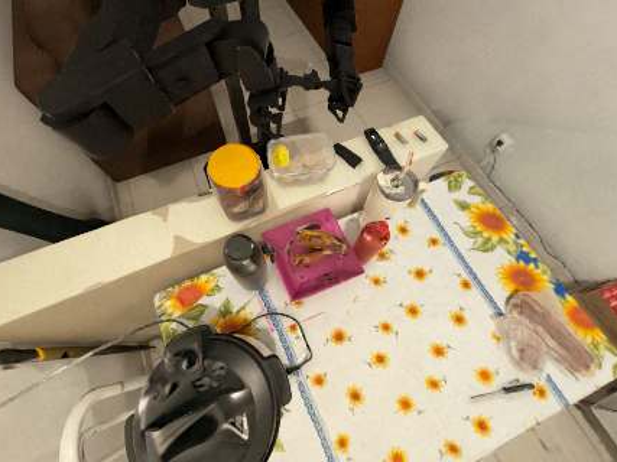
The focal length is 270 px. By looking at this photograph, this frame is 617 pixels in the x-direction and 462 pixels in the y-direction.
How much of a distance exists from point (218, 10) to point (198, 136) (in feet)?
3.83

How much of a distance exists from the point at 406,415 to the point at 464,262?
498mm

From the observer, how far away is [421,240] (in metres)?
0.94

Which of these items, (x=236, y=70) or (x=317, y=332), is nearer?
(x=236, y=70)

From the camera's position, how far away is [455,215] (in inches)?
38.98

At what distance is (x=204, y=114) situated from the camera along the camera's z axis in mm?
1646

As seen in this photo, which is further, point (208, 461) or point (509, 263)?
point (509, 263)

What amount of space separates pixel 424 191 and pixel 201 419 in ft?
2.44

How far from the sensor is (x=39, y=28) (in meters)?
1.11

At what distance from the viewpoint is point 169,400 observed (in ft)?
1.54

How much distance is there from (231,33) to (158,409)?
66.8 centimetres

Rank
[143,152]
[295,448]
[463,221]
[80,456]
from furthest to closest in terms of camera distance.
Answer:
[143,152] > [463,221] > [295,448] > [80,456]

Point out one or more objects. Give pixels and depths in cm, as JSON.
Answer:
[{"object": "white chair", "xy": [72, 449], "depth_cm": 49.7}]

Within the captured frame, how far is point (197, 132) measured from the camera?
5.683ft

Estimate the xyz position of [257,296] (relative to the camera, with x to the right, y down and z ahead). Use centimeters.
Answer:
(-16.2, 20.7, 83.1)

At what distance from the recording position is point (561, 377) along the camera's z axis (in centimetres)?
80.8

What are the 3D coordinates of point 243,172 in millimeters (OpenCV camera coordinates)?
(-153, -136, 611)

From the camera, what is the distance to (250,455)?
452 mm
